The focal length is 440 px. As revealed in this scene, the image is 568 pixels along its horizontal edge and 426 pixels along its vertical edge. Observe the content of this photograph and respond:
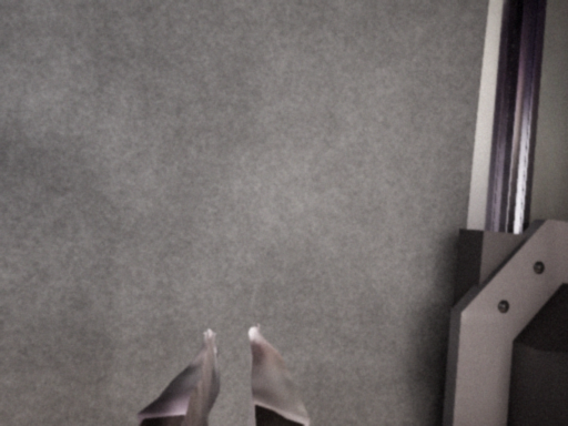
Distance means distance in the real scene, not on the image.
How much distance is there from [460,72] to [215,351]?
0.267m

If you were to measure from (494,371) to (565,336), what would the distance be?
0.044 m

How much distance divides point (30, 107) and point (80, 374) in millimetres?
142

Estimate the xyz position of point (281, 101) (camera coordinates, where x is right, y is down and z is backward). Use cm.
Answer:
(-0.2, -6.7, -26.4)

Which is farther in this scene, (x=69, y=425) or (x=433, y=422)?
(x=433, y=422)

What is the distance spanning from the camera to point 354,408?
11.05 inches

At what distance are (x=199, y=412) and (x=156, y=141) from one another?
17.5cm

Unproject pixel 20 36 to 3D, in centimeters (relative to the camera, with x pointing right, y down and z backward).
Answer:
(-13.4, -9.0, -22.2)

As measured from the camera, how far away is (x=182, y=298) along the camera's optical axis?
24.8 centimetres

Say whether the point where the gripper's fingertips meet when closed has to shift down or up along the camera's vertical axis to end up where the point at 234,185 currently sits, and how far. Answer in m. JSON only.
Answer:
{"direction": "up", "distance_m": 0.052}

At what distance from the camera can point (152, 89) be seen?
0.793 ft

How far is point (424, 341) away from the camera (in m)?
0.296

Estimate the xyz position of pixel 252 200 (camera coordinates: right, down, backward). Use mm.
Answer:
(-19, -8, -259)

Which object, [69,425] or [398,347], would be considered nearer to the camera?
[69,425]

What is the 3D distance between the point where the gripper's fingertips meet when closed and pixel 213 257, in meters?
0.136

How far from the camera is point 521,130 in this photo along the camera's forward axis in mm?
301

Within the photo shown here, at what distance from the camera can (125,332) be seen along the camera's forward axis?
0.239 metres

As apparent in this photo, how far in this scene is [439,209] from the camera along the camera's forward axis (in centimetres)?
29.8

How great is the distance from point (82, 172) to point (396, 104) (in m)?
0.195

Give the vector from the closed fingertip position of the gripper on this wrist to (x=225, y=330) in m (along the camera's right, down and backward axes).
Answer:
(-0.021, 0.033, -0.135)

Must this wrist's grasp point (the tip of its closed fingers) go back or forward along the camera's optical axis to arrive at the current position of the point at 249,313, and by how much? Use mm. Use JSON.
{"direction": "forward", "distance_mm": 139}

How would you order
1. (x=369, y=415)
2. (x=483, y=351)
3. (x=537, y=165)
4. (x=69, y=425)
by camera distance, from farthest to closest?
(x=537, y=165)
(x=369, y=415)
(x=483, y=351)
(x=69, y=425)

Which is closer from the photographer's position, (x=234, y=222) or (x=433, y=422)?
(x=234, y=222)

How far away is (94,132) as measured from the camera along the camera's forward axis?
0.233 meters

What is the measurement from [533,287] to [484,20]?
18.6 centimetres

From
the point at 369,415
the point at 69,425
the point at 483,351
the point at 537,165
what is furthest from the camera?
the point at 537,165

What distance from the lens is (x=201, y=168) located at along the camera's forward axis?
9.84 inches
